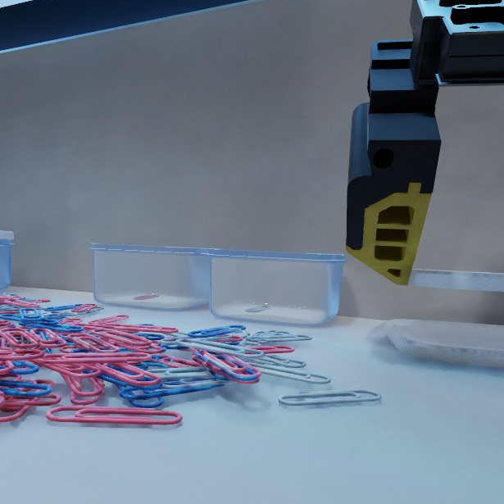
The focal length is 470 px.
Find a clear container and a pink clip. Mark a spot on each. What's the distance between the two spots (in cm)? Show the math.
Clear container: at (292, 278), depth ≈ 25.0 cm
Pink clip: at (92, 419), depth ≈ 10.5 cm
Offset in the image plane ≈ 7.5 cm
Depth offset = 25.0 − 10.5 = 14.5 cm
Total distance = √(offset in the image plane² + depth offset²) = √(7.5² + 14.5²) = 16.3 cm
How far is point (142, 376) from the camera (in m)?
0.121
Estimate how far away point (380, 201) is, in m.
0.150
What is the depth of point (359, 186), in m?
0.147
